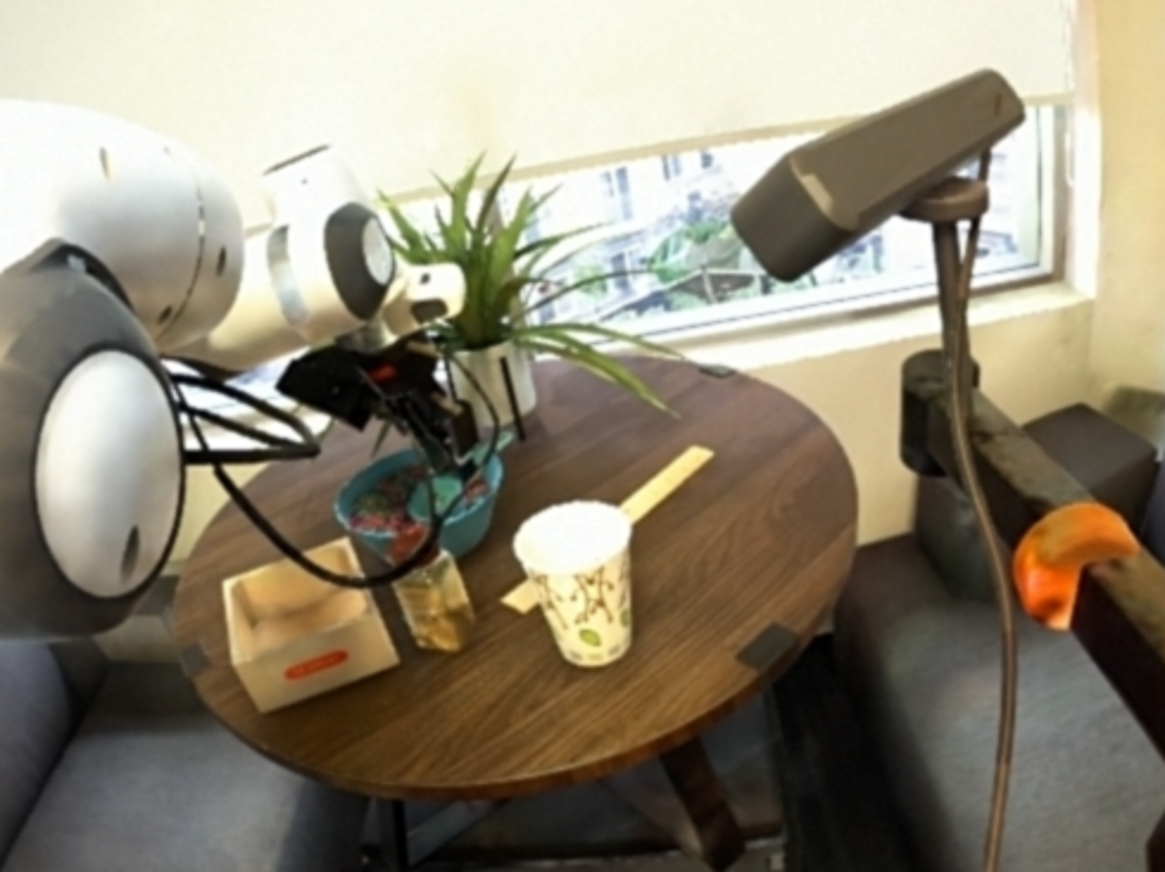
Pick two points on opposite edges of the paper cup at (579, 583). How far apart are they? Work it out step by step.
Actual span ≈ 7.3 cm
Edge pixels: (533, 583), (629, 583)
Apparent span = 629 − 533 = 96 px
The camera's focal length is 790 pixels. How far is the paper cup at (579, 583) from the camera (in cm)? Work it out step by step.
Depth = focal length × actual span ÷ apparent span = 790 × 7.3 ÷ 96 = 60.1 cm
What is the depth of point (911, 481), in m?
1.61
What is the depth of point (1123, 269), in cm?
143.2
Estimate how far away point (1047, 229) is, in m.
1.55
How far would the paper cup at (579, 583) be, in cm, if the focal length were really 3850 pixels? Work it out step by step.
Depth = focal length × actual span ÷ apparent span = 3850 × 7.3 ÷ 96 = 292.8 cm
